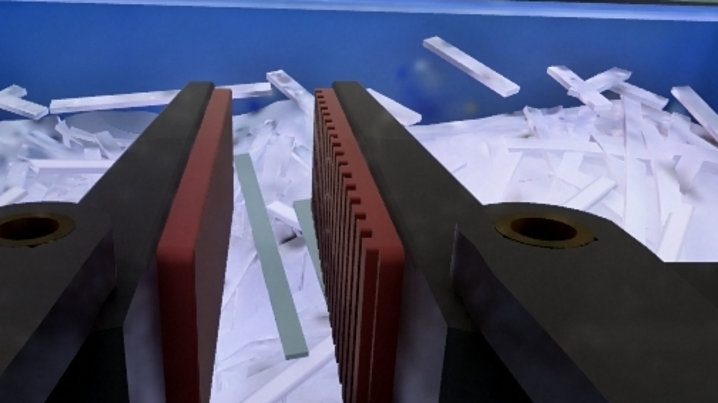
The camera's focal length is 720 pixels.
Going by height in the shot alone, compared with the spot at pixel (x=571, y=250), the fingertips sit higher.
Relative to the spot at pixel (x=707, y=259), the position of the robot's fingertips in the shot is higher.
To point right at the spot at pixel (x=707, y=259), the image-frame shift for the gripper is down.
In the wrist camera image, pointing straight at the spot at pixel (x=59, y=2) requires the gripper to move up.
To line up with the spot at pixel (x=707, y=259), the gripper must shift right.
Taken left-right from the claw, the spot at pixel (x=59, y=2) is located 5.6 centimeters to the left.
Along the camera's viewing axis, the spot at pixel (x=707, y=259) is 14.3 centimeters out.
